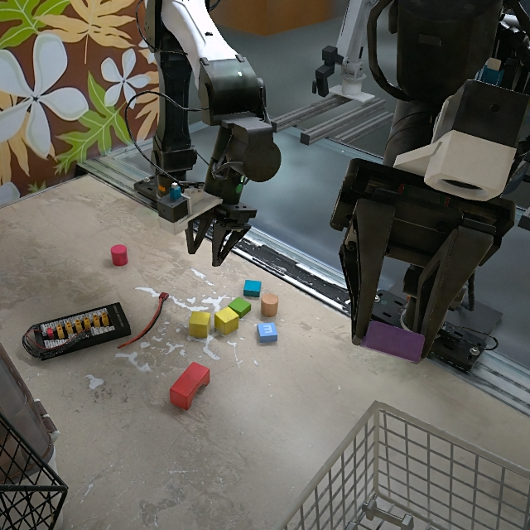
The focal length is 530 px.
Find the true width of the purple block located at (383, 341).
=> around 16 mm
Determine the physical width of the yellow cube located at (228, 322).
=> around 45 mm
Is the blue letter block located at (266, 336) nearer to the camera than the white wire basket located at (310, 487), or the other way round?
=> the white wire basket
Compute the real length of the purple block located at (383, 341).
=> around 31 mm
